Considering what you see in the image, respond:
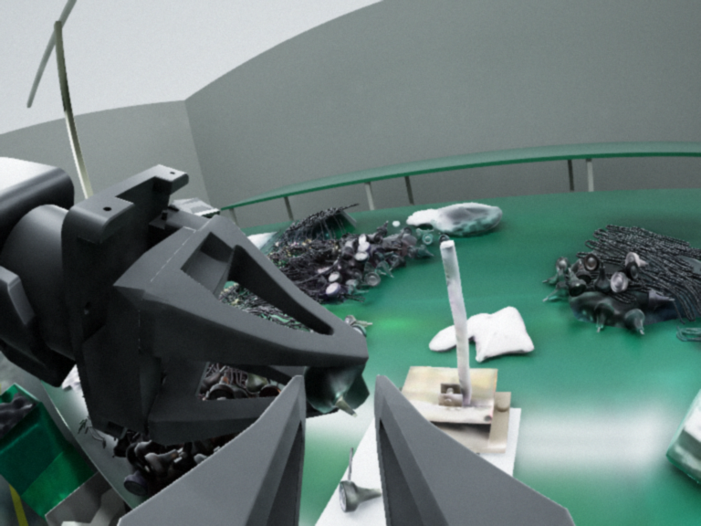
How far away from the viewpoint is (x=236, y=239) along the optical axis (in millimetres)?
124

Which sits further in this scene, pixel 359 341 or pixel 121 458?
pixel 121 458

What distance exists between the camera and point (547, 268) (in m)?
0.504

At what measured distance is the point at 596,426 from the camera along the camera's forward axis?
209 millimetres

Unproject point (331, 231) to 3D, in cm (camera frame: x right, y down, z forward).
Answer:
(-5.6, -9.5, 100.5)

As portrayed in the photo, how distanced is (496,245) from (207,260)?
2.160ft

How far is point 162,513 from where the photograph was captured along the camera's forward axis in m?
0.034

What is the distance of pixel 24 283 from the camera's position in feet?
0.250

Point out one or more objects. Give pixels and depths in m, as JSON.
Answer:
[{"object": "dark bell-shaped cone", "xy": [348, 487], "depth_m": 0.205}, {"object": "crumpled white cloth", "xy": [496, 328], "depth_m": 0.350}]

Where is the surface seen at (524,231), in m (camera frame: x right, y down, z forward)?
(0.402, -0.073, 0.700)

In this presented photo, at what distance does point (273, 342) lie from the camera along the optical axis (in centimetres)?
9.6

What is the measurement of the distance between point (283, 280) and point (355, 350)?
0.126 feet

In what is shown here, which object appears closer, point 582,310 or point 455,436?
point 455,436

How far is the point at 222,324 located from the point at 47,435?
1.613m

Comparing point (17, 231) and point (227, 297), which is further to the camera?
point (227, 297)

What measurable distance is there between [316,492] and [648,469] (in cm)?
27.2

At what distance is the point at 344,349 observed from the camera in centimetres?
11.6

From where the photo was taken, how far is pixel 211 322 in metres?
0.083
